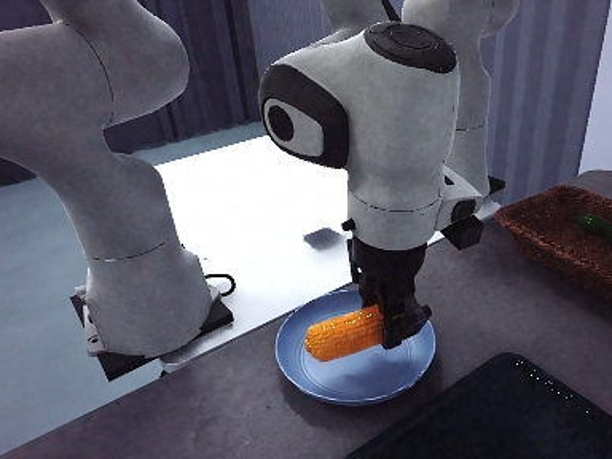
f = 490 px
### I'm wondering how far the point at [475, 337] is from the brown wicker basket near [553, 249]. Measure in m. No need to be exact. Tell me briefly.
Just about 0.18 metres.

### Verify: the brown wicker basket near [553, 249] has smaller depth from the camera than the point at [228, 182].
yes

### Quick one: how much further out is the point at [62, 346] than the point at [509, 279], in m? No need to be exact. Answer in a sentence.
The point at [62, 346] sits 1.16 metres further back.

